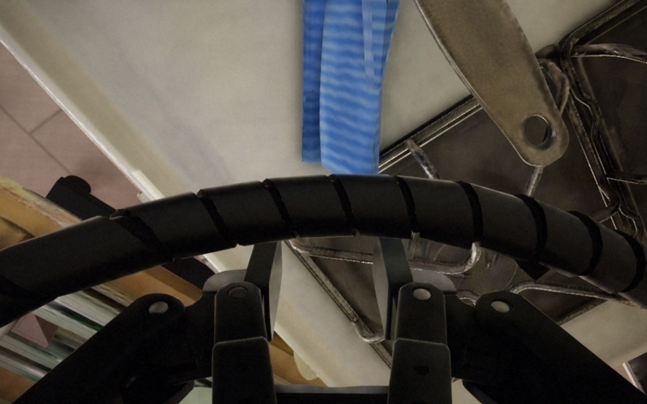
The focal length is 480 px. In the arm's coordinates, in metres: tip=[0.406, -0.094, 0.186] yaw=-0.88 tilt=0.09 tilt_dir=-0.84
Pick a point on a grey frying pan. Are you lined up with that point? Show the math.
Grey frying pan: pixel (481, 26)
Going straight down, the gripper lands at: (304, 120)
Offset right in the picture ≈ 0.063 m
Offset up in the picture ≈ 0.067 m
Picture right, in the arm's axes = (cos(yaw), sin(yaw)) = (cos(-0.88), sin(-0.88)) = (0.637, -0.771)
Picture up, in the arm's axes = (-sin(yaw), cos(yaw)) = (0.771, 0.637)
Move = offset right * picture right + offset up * picture up = 0.063 * (0.637, -0.771) + 0.067 * (0.771, 0.637) = (0.092, -0.006) m
New position = tip + move = (0.406, -0.094) + (0.092, -0.006) = (0.498, -0.100) m
Length of the move = sqrt(0.092^2 + (-0.006)^2) = 0.092 m
Lined up (within 0.02 m)? 0.092 >= 0.02, so no
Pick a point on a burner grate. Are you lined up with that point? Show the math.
Burner grate: pixel (559, 78)
Going straight down, the gripper lands at: (304, 120)
Offset right in the picture ≈ 0.151 m
Offset up in the picture ≈ 0.027 m
Picture right, in the arm's axes = (cos(yaw), sin(yaw)) = (cos(-0.88), sin(-0.88)) = (0.637, -0.771)
Picture up, in the arm's axes = (-sin(yaw), cos(yaw)) = (0.771, 0.637)
Move = offset right * picture right + offset up * picture up = 0.151 * (0.637, -0.771) + 0.027 * (0.771, 0.637) = (0.117, -0.099) m
New position = tip + move = (0.406, -0.094) + (0.117, -0.099) = (0.523, -0.193) m
Length of the move = sqrt(0.117^2 + (-0.099)^2) = 0.153 m
Lined up (within 0.02 m)? 0.153 >= 0.02, so no
